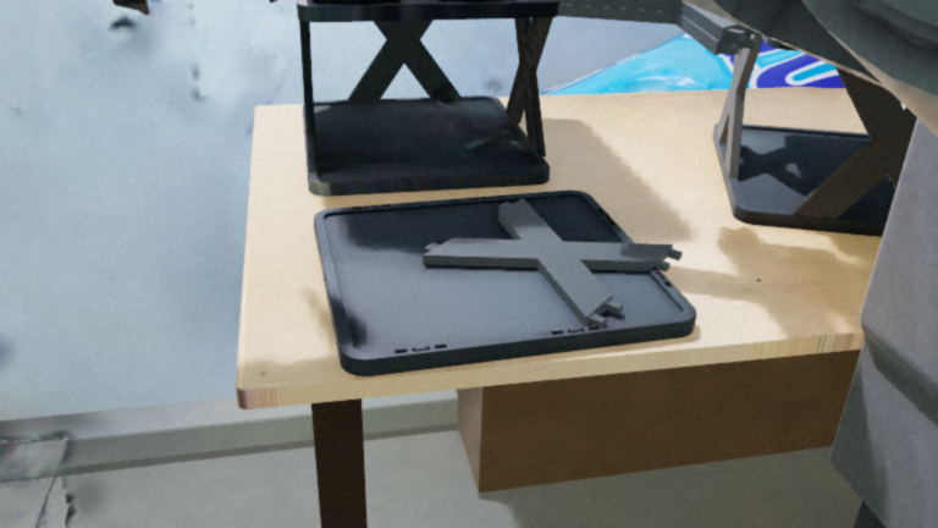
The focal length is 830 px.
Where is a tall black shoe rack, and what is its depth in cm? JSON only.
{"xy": [349, 135], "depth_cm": 94.3}
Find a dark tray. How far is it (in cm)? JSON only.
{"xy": [410, 331], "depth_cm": 58.9}
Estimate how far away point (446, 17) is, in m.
0.761
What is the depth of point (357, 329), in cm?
59.0
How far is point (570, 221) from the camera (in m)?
0.756
